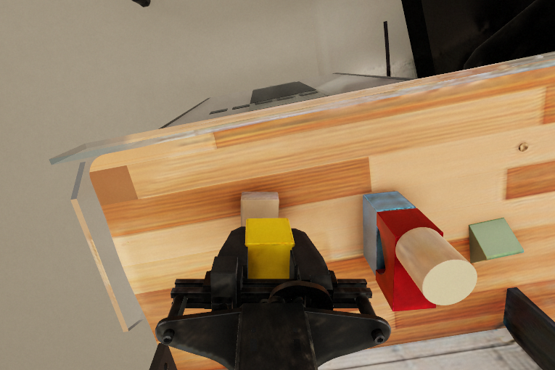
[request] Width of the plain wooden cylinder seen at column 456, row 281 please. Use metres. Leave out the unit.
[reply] 0.029
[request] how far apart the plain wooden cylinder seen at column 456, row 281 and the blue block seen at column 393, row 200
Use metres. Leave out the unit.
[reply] 0.073
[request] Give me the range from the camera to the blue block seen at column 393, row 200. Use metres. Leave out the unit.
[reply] 0.210
